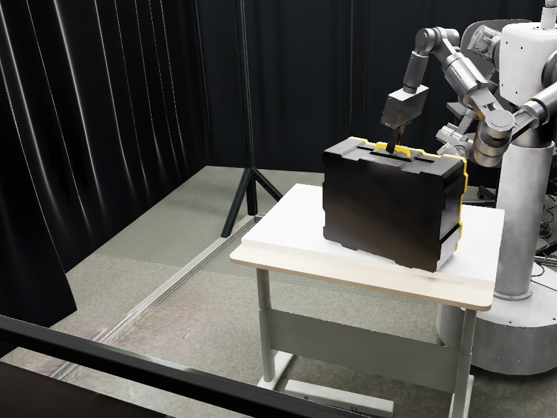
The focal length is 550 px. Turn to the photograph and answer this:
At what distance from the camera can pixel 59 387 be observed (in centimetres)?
116.3

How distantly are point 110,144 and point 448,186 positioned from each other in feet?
7.49

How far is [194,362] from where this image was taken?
88.61 inches

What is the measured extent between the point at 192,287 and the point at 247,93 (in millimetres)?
1102

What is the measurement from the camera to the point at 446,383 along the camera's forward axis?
1759 mm

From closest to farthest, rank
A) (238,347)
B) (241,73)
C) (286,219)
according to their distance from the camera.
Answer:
(286,219)
(238,347)
(241,73)

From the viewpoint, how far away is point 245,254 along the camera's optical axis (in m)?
1.77

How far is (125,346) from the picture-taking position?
2363 mm

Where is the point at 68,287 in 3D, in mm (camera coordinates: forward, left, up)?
(2558, 969, -364)

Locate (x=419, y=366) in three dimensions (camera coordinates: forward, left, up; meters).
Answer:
(1.776, -0.460, -0.514)

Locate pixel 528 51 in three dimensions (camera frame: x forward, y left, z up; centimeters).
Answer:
(165.9, -76.5, 48.2)

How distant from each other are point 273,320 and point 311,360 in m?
0.39

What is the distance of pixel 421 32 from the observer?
1.40 meters

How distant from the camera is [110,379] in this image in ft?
7.17

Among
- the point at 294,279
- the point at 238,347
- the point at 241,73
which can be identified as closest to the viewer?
the point at 238,347

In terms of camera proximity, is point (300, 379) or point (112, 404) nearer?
point (112, 404)

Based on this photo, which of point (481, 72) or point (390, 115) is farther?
point (481, 72)

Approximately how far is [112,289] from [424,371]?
1648 mm

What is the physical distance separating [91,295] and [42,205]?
50.7 centimetres

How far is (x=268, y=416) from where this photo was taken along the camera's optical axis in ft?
3.35

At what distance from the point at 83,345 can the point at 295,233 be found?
827 mm

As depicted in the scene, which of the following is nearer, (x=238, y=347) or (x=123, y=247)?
(x=238, y=347)

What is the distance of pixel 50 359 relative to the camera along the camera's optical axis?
231.0 centimetres
